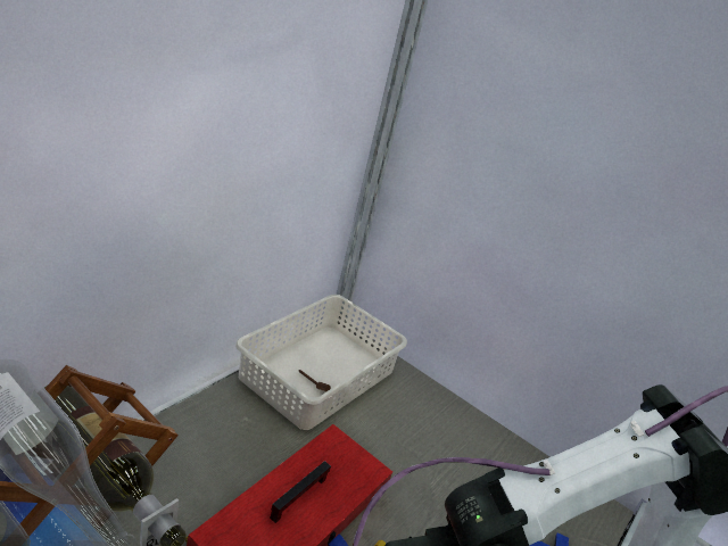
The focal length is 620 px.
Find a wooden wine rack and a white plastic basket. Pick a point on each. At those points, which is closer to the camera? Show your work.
Wooden wine rack: pixel (167, 436), depth ≈ 82.6 cm
White plastic basket: pixel (276, 375), depth ≈ 108.8 cm
Compare the depths: 82.6 < 108.8
Answer: wooden wine rack
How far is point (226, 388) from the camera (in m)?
1.158
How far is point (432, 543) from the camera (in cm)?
65.0
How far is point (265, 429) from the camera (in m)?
1.093
